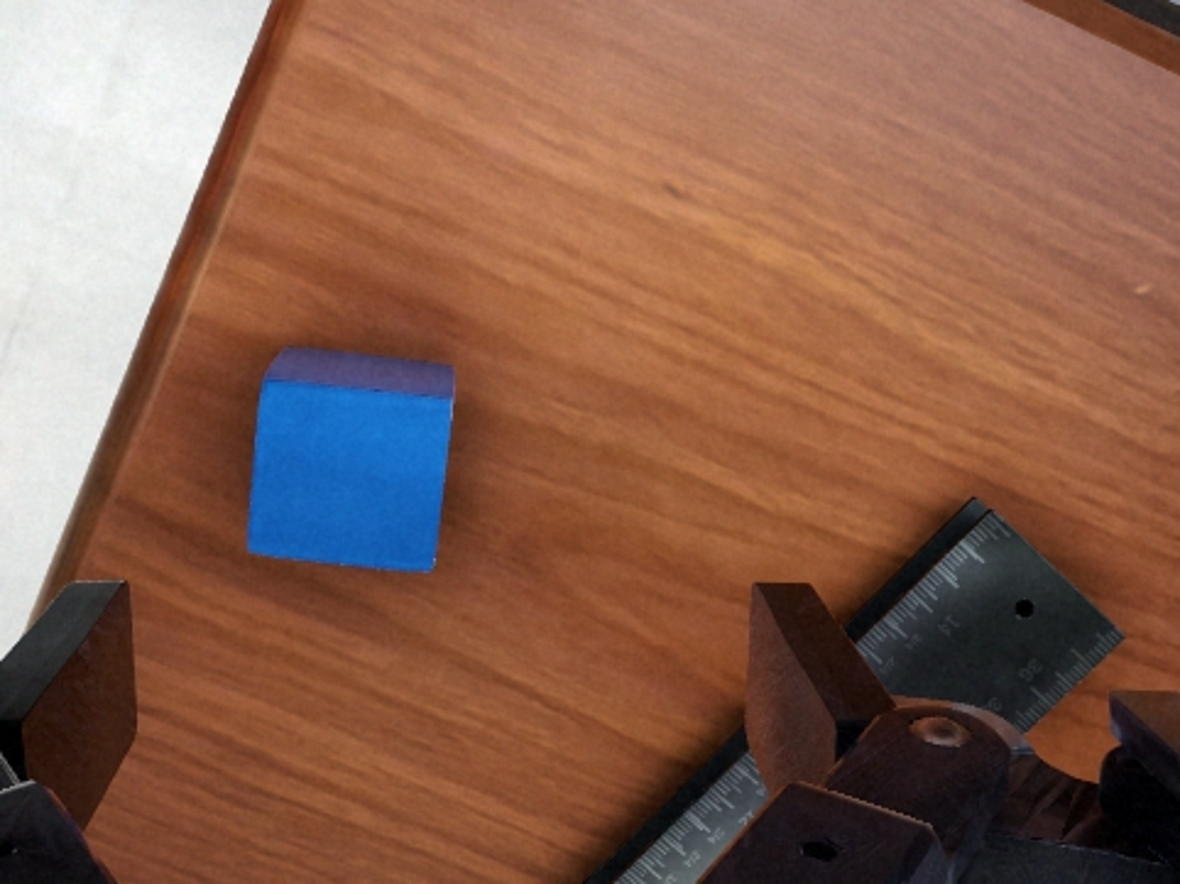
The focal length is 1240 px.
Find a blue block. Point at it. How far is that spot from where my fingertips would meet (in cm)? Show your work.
Where the fingertips would meet: at (440, 621), depth ≈ 16.6 cm
Blue block: at (370, 478), depth ≈ 19.4 cm
Ahead = object depth - fingertip depth = 19.4 - 16.6 = 2.8 cm
Right of the fingertips ≈ -1.2 cm
Down from the fingertips ≈ -1.6 cm
Distance = √(ahead² + right² + down²) = √(2.8² + (-1.2)² + (-1.6)²) = 3.4 cm
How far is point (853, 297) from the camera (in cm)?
22.0
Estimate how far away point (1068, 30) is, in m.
0.21
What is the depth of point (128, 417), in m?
0.22
